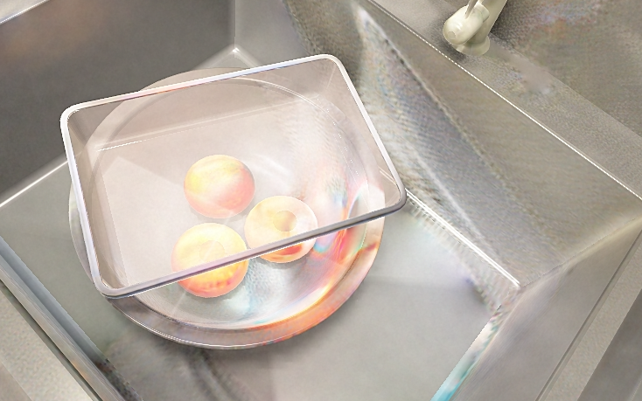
The straight-line distance between the spot at [488, 5] and the clear plastic box seen at [294, 162] is 9 inches.
As far as I can tell, the spot at [320, 298] is 20 inches from the camera.
The distance of the spot at [358, 101] from the spot at [97, 275] is about 12 inches.
The nearer to the camera, of the spot at [358, 101] and the spot at [478, 24], is the spot at [478, 24].
